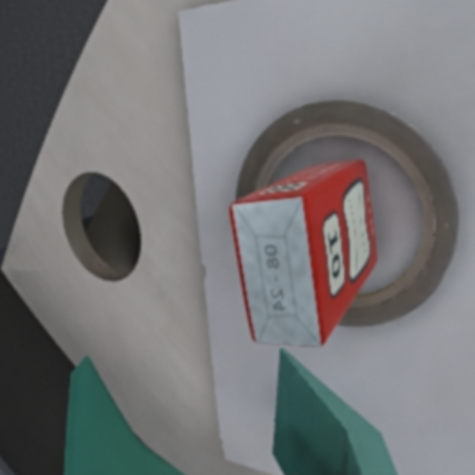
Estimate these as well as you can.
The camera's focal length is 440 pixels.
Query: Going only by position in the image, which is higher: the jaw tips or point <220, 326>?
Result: point <220, 326>
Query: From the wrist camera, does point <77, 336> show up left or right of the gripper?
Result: left
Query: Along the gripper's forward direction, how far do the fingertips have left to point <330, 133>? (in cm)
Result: 8.3 cm
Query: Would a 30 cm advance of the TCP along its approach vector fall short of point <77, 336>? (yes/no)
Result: no
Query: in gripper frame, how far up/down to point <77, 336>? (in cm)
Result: 9.5 cm down
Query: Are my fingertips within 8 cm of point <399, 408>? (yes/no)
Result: no
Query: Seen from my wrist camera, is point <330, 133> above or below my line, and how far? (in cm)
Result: 7.5 cm up
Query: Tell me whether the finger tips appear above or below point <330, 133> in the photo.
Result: below
